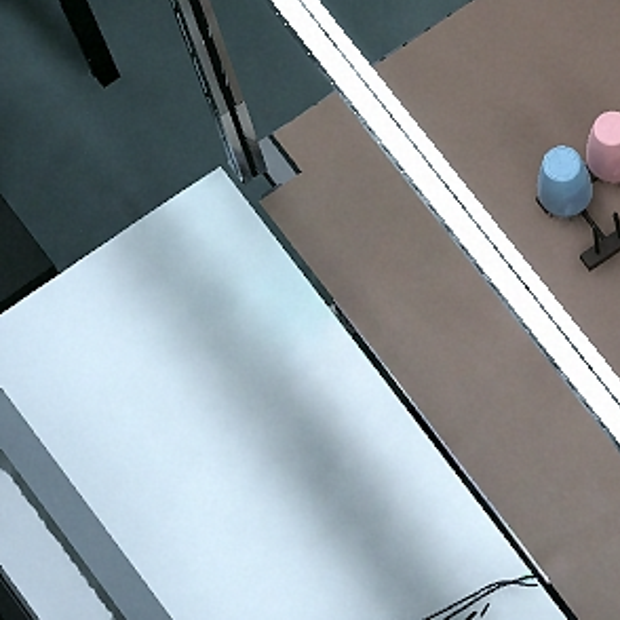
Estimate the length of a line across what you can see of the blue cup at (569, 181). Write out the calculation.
True size: about 7.3 cm
Edges: (538, 181), (589, 181)
Size in the image = 589 - 538 = 51 px
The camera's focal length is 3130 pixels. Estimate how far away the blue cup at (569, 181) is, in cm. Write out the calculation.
Distance = focal length * true size / size in the image = 3130 * 7.3 / 51 = 448.0 cm
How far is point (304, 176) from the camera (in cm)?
450.5
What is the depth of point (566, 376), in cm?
315.9
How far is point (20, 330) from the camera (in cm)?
443.7
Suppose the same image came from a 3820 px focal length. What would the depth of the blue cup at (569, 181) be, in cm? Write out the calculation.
Distance = focal length * true size / size in the image = 3820 * 7.3 / 51 = 546.8 cm
